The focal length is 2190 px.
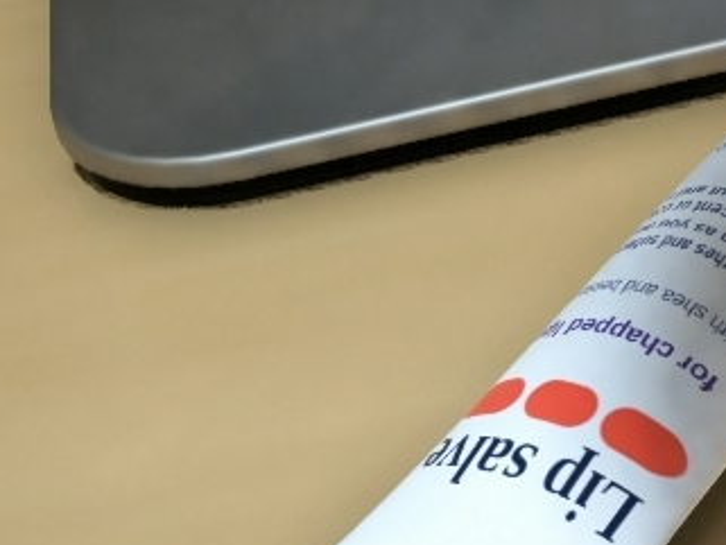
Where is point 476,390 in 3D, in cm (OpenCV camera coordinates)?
(1.0, 1.1, 19.7)

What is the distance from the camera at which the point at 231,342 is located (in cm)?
21.1

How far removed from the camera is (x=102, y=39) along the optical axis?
0.250 metres

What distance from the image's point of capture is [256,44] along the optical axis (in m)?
0.243

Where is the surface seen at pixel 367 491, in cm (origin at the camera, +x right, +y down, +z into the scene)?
(0.0, 1.9, 18.9)

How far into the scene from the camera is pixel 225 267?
22.1 cm

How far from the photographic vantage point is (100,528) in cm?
19.2

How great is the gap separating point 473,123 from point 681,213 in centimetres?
4.6

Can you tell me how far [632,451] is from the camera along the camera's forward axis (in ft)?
0.552

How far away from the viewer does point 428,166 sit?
22.9cm

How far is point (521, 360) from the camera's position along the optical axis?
0.181 m

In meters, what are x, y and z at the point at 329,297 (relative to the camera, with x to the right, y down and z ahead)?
(-0.003, 0.002, 0.214)

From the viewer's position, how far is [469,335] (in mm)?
204
